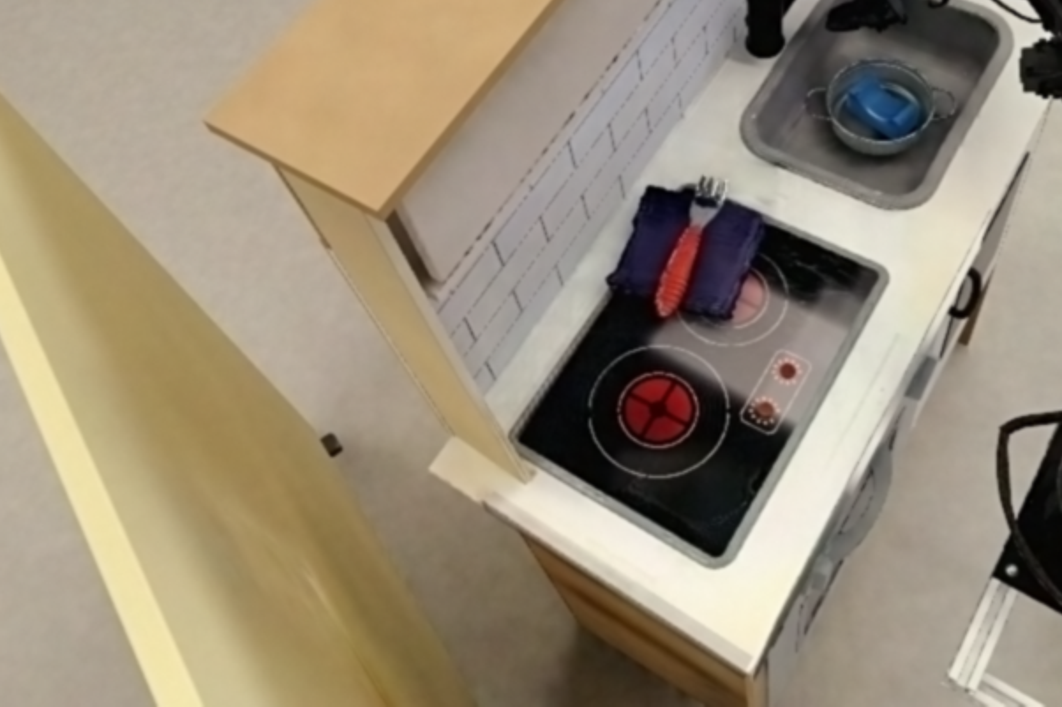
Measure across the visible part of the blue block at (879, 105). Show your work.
Real span ≈ 6.9 cm
Edges: (852, 87), (913, 128)
Apparent span = √((913 - 852)² + (128 - 87)²) = 73 px
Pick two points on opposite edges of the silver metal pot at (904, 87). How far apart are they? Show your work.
Real span ≈ 10.1 cm
Edges: (837, 135), (922, 73)
Apparent span = √((922 - 837)² + (135 - 73)²) = 105 px
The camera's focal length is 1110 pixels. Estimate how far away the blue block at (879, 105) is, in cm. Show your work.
Distance = focal length · real span / apparent span = 1110 · 6.9 / 73 = 104.9 cm
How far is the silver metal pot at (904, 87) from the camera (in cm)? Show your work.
Distance = focal length · real span / apparent span = 1110 · 10.1 / 105 = 106.8 cm
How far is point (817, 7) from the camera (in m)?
1.05
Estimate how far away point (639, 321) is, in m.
0.90
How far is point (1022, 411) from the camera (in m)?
1.52
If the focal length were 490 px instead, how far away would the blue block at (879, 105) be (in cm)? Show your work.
Distance = focal length · real span / apparent span = 490 · 6.9 / 73 = 46.3 cm
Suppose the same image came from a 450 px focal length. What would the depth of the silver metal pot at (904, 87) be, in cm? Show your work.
Distance = focal length · real span / apparent span = 450 · 10.1 / 105 = 43.3 cm
